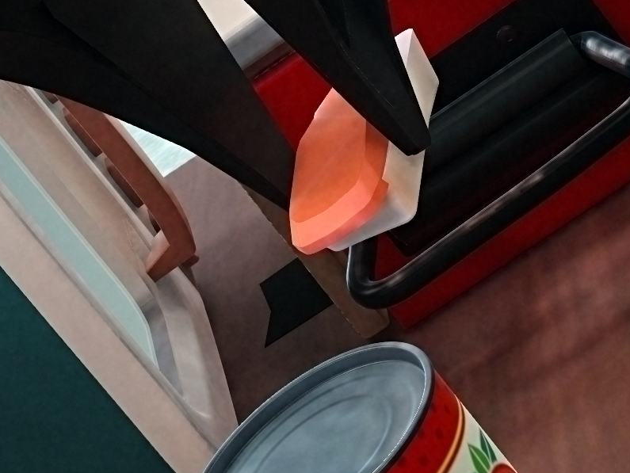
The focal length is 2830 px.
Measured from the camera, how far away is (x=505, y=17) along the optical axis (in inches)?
29.95

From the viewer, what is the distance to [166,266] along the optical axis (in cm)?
85.1

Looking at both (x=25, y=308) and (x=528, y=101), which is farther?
(x=528, y=101)

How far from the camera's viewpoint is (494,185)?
30.55 inches

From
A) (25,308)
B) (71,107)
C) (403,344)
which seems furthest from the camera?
(71,107)

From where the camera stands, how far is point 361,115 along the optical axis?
649 millimetres

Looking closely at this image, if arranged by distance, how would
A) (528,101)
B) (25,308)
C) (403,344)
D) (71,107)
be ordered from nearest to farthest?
(403,344)
(25,308)
(528,101)
(71,107)

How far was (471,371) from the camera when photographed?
758mm

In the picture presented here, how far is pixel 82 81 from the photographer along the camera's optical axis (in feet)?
2.076

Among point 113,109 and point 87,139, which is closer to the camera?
point 113,109

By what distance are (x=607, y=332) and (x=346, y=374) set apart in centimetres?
13.0

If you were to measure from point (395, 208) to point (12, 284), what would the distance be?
113 mm

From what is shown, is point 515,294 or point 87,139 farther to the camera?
point 87,139

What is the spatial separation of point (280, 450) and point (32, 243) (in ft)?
0.409

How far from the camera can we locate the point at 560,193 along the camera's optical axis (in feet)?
2.575

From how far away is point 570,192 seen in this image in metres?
0.785

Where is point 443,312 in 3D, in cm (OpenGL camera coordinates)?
(3.6, -2.1, -79.5)

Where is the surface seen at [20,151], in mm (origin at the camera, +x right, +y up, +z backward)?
(-85, 25, -818)

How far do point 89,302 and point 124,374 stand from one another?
2.1 cm

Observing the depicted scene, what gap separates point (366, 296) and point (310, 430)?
127mm

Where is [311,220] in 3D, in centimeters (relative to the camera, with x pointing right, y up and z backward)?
(-0.1, 0.4, -65.2)

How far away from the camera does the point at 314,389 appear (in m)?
0.622
